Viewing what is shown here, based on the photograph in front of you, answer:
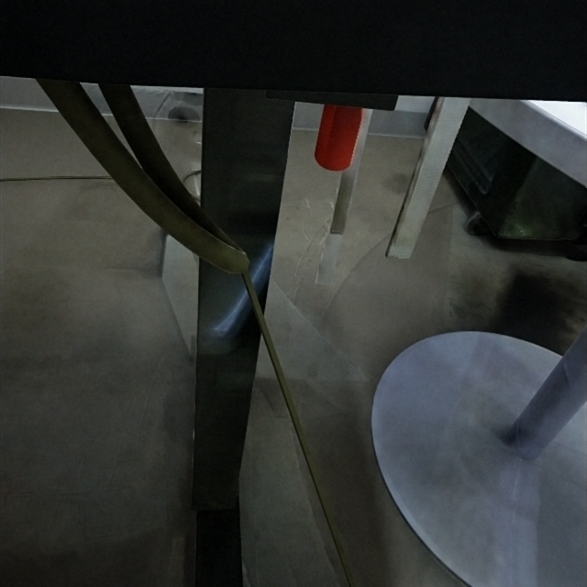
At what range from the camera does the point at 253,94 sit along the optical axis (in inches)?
14.19

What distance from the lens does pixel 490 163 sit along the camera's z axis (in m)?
1.461

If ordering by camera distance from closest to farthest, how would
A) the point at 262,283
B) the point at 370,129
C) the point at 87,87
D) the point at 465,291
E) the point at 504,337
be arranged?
the point at 262,283 < the point at 504,337 < the point at 465,291 < the point at 87,87 < the point at 370,129

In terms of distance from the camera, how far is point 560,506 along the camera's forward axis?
923 mm

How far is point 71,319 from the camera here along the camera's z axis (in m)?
1.089

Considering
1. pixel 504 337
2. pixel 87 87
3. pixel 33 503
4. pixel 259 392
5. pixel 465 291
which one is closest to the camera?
pixel 33 503

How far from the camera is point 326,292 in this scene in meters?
1.263

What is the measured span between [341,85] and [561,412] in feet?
3.028

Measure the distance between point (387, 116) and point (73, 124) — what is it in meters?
1.803

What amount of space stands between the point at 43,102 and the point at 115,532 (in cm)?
137.3

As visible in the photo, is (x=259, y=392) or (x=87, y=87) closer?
(x=259, y=392)

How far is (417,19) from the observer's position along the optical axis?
90 millimetres

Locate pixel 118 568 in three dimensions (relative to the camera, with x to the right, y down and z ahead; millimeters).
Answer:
(-248, 390, 770)

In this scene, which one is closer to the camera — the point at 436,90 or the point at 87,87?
the point at 436,90

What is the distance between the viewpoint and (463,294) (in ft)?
4.365

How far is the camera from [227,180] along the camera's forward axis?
404mm

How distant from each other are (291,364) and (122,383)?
324 millimetres

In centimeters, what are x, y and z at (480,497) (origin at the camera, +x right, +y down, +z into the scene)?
(31.5, 34.5, 91.5)

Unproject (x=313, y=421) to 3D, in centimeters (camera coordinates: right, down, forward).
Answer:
(3.6, 23.6, 99.8)

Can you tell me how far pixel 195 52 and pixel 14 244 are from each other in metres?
1.292

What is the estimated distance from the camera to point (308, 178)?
162.1 cm

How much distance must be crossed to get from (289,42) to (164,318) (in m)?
1.076
